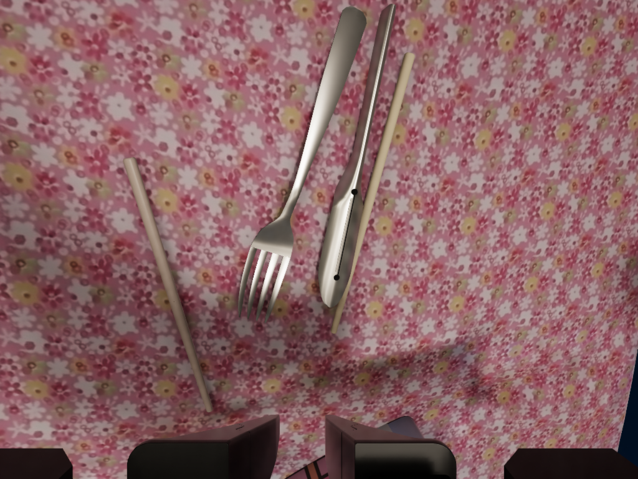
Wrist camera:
<question>Could you work out the distance between the silver metal utensil @ <346, 199> and the steel fork @ <344, 45>? Answer in a sentence.</question>
<answer>From the silver metal utensil @ <346, 199> to the steel fork @ <344, 45> it is 3.5 inches.</answer>
<question>Estimate the camera's range to the silver metal utensil @ <346, 199>. Answer in a sentence.</question>
<answer>In this image, the depth of the silver metal utensil @ <346, 199> is roughly 9.5 inches.</answer>
<question>Determine the distance from the beige chopstick @ <184, 327> to the surface at <146, 472>. Answer in a sentence.</question>
<answer>The distance of the beige chopstick @ <184, 327> from the surface at <146, 472> is about 5.3 inches.</answer>
<question>how far is it the surface at <356, 33> to the surface at <553, 471>
Answer in a sentence.</question>
<answer>The distance of the surface at <356, 33> from the surface at <553, 471> is about 8.8 inches.</answer>
<question>What's farther from the viewpoint: the steel fork @ <344, 45> or the surface at <553, 471>? Answer in a sentence.</question>
<answer>In terms of distance to the camera, between the steel fork @ <344, 45> and the surface at <553, 471> the larger belongs to the steel fork @ <344, 45>.</answer>
<question>Estimate the camera's range to the surface at <146, 472>. Answer in a sentence.</question>
<answer>The surface at <146, 472> lies at roughly 4.3 inches from the camera.</answer>
